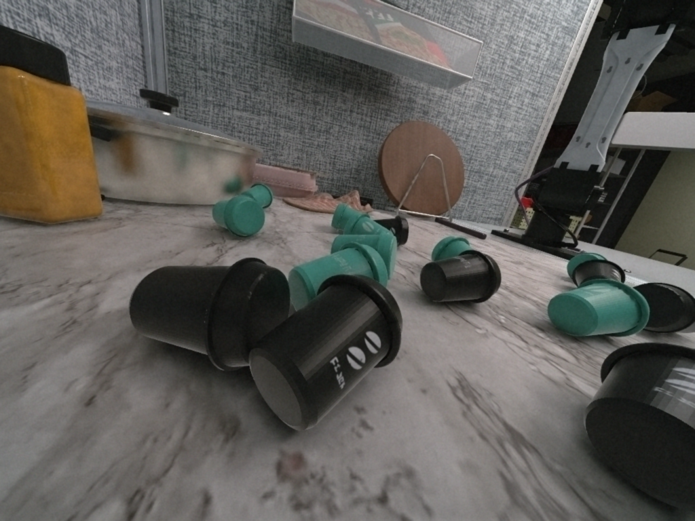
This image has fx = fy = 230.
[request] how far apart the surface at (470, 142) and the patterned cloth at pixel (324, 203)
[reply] Around 545 mm
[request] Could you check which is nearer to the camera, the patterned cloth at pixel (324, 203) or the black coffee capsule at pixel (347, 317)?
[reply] The black coffee capsule
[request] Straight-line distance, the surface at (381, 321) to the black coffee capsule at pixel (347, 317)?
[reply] Around 12 mm
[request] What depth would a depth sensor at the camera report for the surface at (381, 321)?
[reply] Around 72 mm
